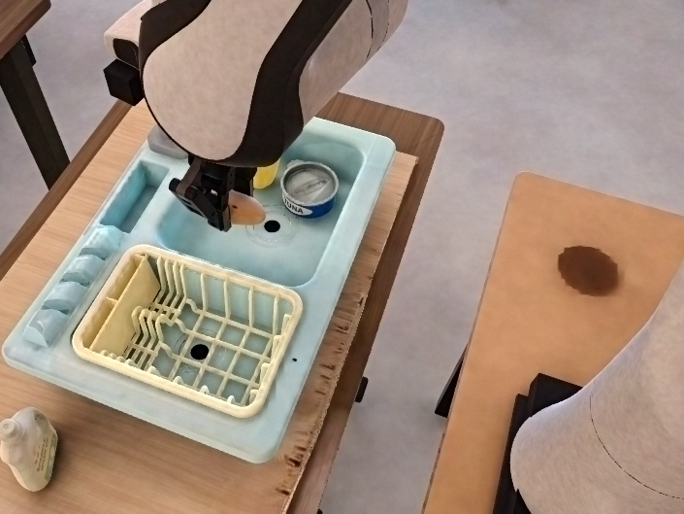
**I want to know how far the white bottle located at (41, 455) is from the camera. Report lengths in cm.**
53.5 centimeters.

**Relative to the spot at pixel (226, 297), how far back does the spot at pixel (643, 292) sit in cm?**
14.4 centimeters.

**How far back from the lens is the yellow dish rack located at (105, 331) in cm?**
55.8 centimeters.

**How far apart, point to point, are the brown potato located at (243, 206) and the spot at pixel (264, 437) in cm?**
22.2 centimeters.

